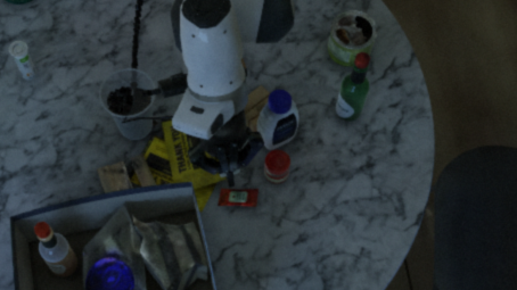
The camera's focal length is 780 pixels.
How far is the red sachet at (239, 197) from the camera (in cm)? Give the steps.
True size ≈ 6.8 cm
Opposite edges: (218, 197), (257, 197)
Apparent size = 257 - 218 = 39 px
Distance = focal length * true size / apparent size = 780 * 6.8 / 39 = 136.0 cm
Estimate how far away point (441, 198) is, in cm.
168.6
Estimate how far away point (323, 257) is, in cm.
133.1
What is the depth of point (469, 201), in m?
1.670
